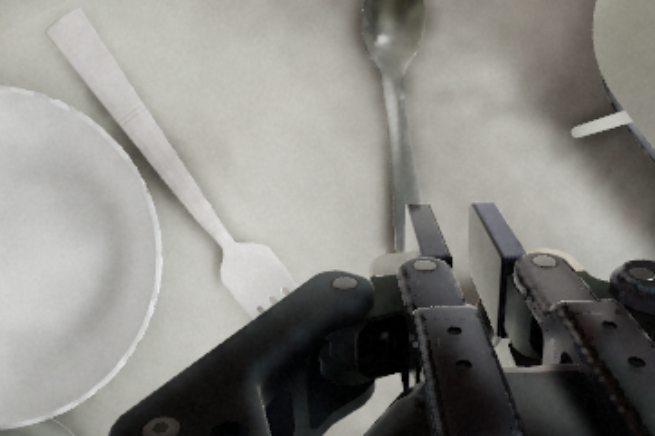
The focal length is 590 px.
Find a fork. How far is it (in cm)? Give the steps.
Position in the image: (93, 60)
Opposite edges: (64, 14), (269, 296)
Apparent span = √((269 - 64)² + (296 - 14)²) = 349 px
Actual span ≈ 15.6 cm
Distance from the camera = focal length × actual span / apparent span = 590 × 15.6 / 349 = 26.4 cm
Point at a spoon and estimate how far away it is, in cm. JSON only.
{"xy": [398, 8], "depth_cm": 26.7}
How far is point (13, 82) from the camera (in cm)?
26.4
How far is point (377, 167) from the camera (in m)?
0.27
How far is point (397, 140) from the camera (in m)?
0.27
